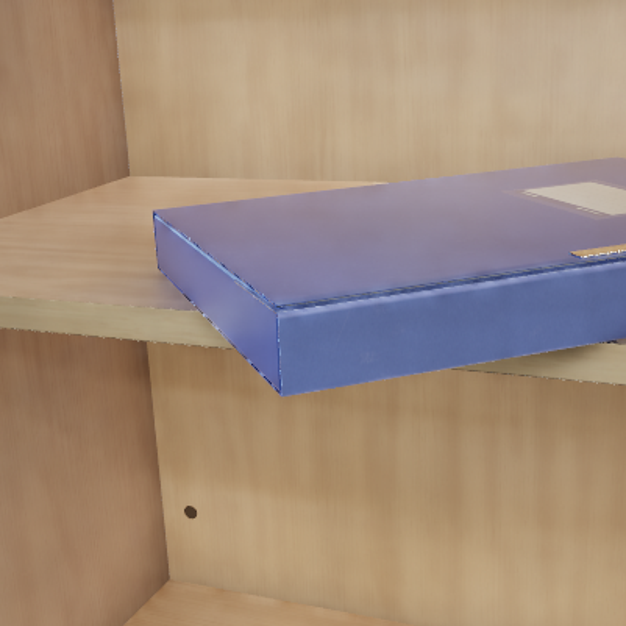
Of point (355, 197) and point (450, 439), which is a longer way from the camera?
A: point (450, 439)
B: point (355, 197)
A
How far is it from point (67, 13) over to point (489, 531)?
A: 4238mm
B: 2156mm
C: 1096mm
D: 558mm
D
please estimate depth for point (334, 105)
A: 894mm
B: 1657mm
A
